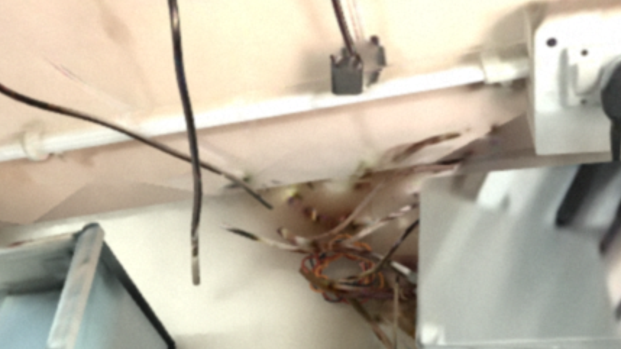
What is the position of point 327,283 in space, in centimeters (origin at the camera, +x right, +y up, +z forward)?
(1.5, -8.8, 58.9)

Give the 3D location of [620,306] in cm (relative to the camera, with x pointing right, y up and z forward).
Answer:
(18.1, -7.7, 41.5)

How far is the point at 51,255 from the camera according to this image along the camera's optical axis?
1.725ft

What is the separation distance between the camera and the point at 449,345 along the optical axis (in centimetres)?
42.9

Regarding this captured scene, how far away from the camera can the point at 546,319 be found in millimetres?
422

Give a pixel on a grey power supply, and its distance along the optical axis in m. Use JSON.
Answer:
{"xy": [529, 242], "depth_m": 0.465}

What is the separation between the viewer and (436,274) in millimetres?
466

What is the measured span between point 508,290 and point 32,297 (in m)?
0.336

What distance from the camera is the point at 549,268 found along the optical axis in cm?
44.7

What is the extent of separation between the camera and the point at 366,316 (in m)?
0.574

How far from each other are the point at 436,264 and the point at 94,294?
235mm

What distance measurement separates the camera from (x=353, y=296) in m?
0.575

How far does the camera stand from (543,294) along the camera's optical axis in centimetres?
43.4

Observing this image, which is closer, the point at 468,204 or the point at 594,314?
the point at 594,314

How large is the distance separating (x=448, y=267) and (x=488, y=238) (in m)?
0.035

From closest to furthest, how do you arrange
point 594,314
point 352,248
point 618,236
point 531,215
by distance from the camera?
point 594,314, point 618,236, point 531,215, point 352,248

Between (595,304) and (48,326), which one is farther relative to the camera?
(48,326)
